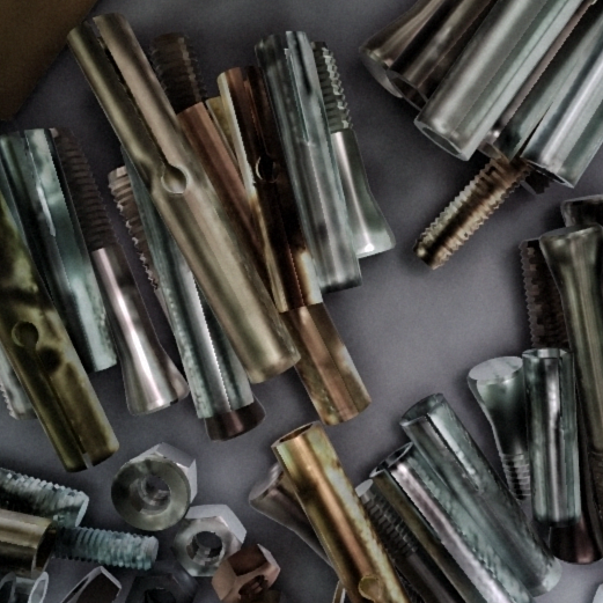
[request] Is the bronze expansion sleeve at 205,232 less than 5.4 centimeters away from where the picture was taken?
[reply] no
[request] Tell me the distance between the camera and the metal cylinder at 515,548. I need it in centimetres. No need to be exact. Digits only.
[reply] 12
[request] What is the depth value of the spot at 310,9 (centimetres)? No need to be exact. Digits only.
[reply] 12
